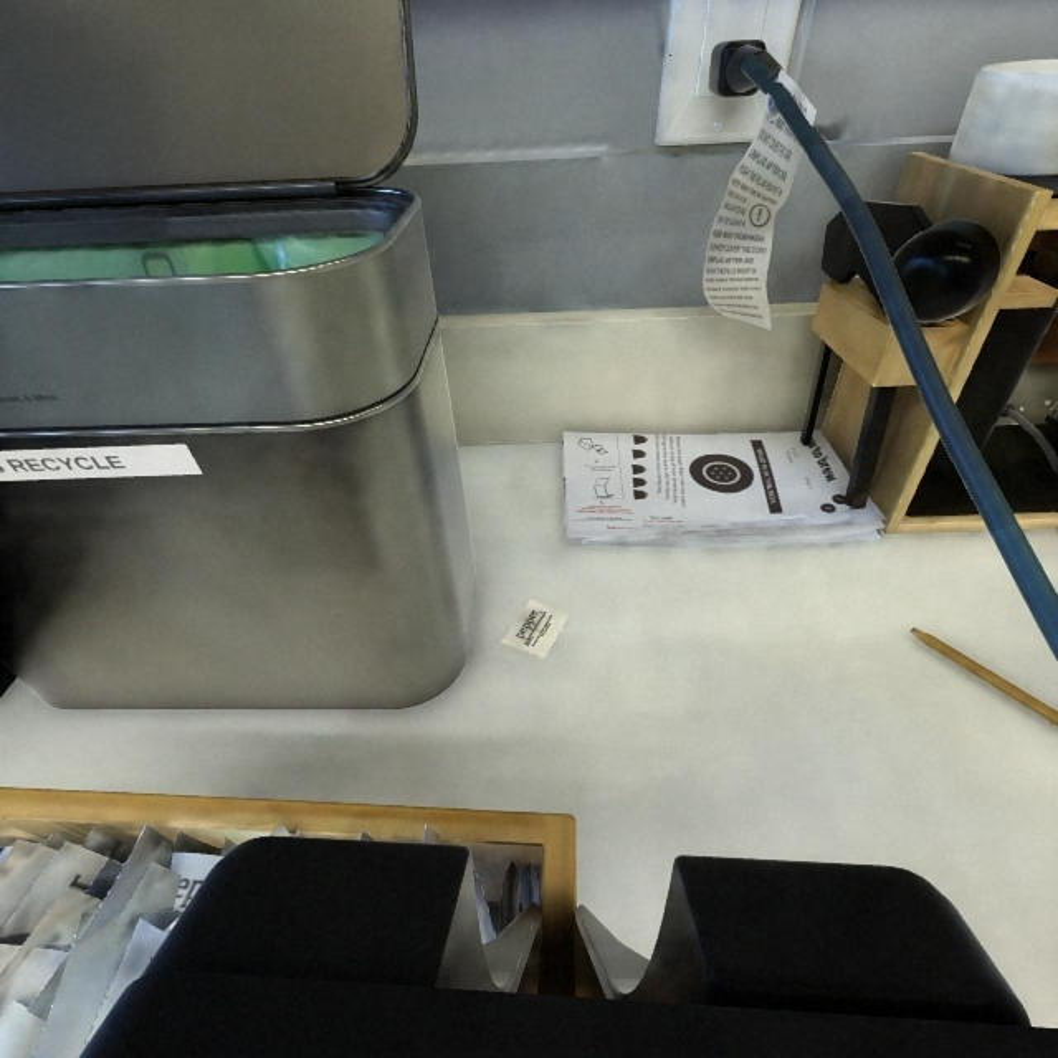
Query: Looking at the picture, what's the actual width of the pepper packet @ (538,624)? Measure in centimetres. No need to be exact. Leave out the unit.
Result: 3
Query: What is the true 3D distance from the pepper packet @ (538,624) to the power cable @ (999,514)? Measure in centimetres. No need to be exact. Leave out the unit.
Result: 22
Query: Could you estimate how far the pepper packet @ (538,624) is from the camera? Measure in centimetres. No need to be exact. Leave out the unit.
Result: 34
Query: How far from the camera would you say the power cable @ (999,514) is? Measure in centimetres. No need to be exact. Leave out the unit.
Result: 19
